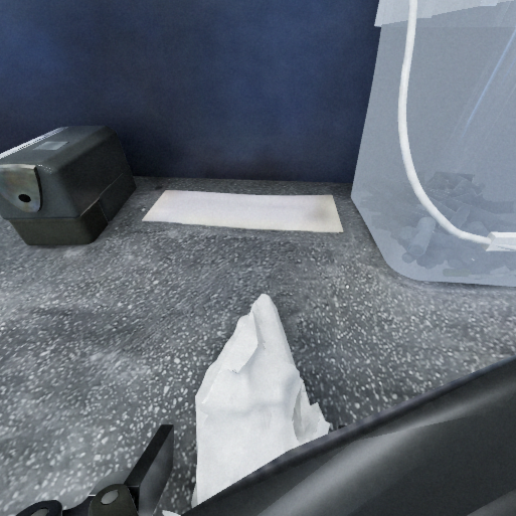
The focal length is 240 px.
Operator: Ignoring left-right and up-down, how far ahead of the fingers along the approach axis is the surface at 300,184? In m, please.
Robot: 0.240 m
Operator: Ignoring left-right and up-down, how far ahead of the fingers along the approach axis is the flat strip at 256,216? In m, please.
Robot: 0.169 m
Operator: What's the vertical misalignment between the gripper heading and the flat strip, seen in the wrist cam? In m, please.
Robot: 0.167 m up
Operator: What would it take, sideways and vertically, for the arm to point at the surface at 300,184? In m, please.
Robot: 0.077 m to the right, 0.242 m up
